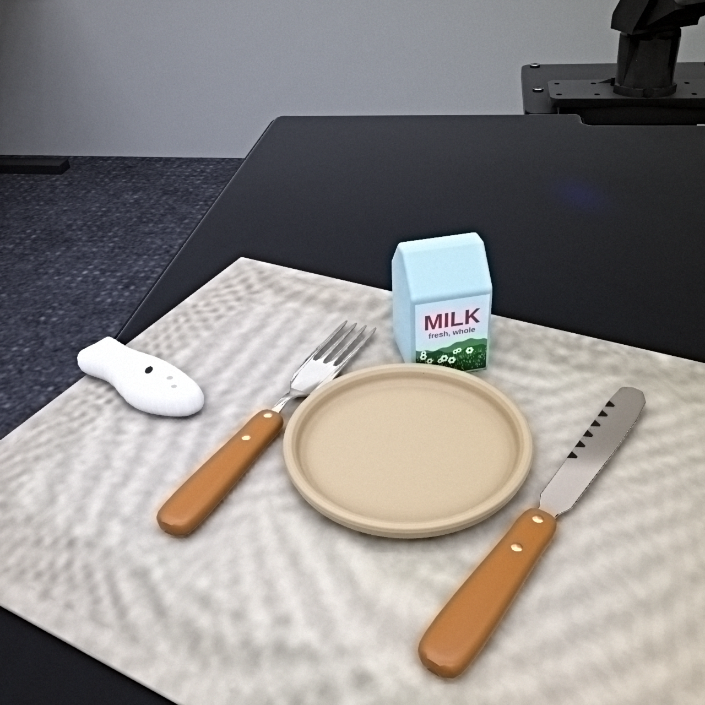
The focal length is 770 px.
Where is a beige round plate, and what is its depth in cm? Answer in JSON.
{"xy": [404, 480], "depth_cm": 37.3}
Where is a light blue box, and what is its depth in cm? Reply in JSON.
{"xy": [436, 281], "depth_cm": 41.7}
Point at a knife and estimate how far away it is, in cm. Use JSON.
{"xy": [484, 586], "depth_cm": 31.3}
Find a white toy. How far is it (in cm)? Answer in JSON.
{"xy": [158, 392], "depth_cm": 42.5}
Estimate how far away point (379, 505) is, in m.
0.359
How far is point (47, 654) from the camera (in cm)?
31.4
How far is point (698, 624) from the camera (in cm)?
30.5
